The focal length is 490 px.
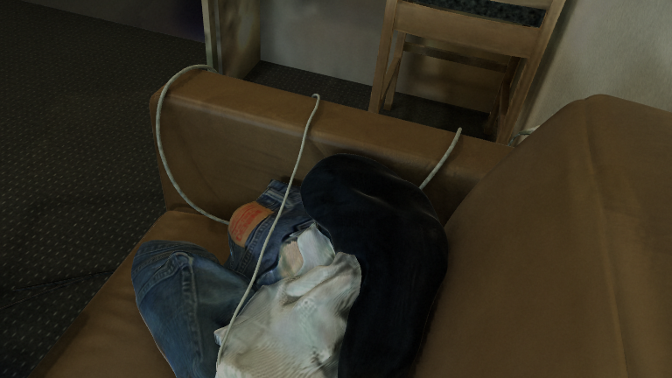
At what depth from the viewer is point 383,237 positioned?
0.611 meters

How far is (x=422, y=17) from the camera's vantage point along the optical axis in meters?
1.401

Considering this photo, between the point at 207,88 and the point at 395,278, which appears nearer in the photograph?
the point at 395,278

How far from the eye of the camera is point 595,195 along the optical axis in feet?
1.469

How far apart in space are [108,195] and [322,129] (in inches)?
43.21

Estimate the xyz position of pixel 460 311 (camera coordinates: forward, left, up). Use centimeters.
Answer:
(51.4, -13.1, -13.0)

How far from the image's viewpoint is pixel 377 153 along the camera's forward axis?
746 millimetres

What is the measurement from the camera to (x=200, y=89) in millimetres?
810

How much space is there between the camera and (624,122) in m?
0.531

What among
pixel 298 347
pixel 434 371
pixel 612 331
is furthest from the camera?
pixel 298 347

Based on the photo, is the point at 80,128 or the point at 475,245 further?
the point at 80,128

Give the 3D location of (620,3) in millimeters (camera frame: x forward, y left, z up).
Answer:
(942, -550, 359)

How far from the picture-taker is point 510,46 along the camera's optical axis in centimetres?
138.5

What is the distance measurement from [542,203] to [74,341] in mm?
668

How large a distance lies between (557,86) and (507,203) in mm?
851

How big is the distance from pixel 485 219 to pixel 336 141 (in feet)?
0.879

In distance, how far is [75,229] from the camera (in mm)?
1468

